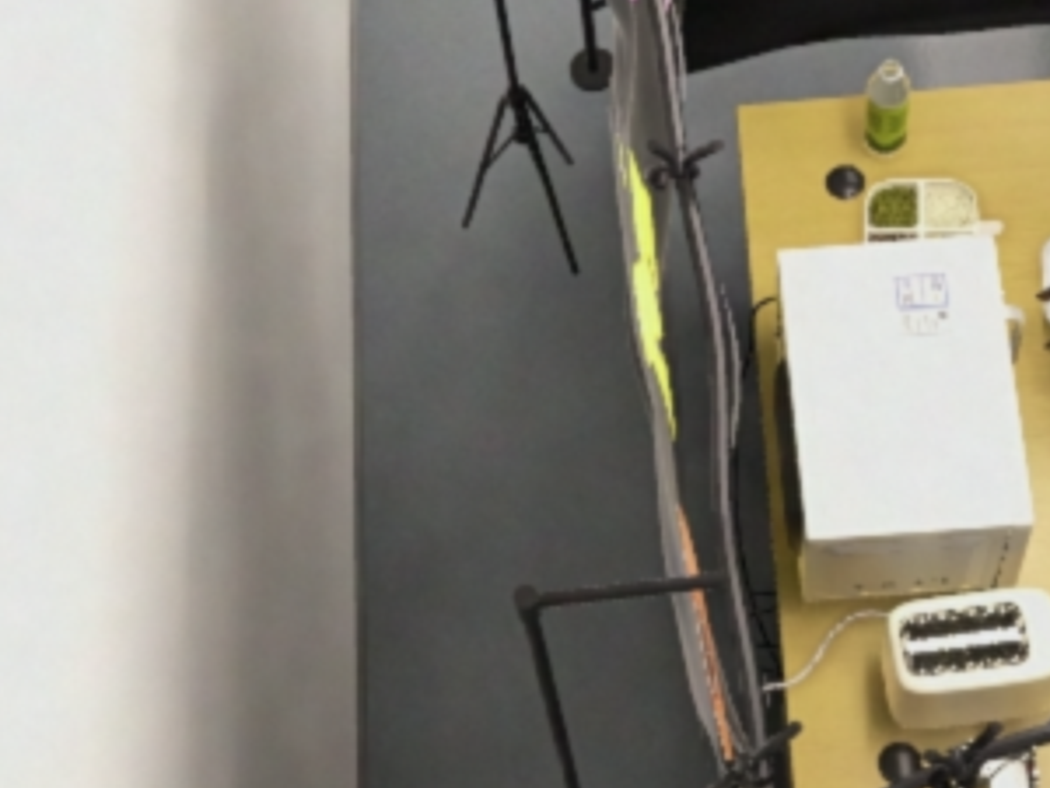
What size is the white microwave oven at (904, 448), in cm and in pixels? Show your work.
Actual span: about 47.6 cm
Opposite edges: (890, 242), (915, 594)
Span in pixels = sqrt((915 - 890)^2 + (594 - 242)^2) = 353 px
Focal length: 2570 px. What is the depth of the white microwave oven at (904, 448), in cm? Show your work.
Depth = focal length * actual span / span in pixels = 2570 * 47.6 / 353 = 346.5 cm
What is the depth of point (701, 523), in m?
4.37
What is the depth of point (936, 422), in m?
3.36
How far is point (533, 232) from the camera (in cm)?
463.6
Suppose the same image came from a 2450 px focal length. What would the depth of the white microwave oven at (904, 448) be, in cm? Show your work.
Depth = focal length * actual span / span in pixels = 2450 * 47.6 / 353 = 330.4 cm
